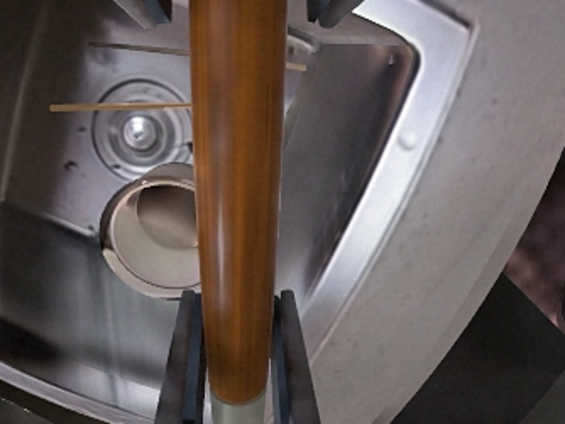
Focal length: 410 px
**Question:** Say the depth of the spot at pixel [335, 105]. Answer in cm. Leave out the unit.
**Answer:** 29.8

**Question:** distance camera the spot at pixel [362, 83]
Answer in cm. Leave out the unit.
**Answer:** 25.7

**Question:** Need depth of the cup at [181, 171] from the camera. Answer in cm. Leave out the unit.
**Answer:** 37.3

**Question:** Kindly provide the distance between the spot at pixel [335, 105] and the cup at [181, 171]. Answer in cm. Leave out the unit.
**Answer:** 15.9

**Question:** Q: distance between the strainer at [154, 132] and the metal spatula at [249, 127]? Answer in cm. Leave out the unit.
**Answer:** 34.3

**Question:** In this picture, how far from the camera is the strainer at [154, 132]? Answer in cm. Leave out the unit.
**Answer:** 39.7

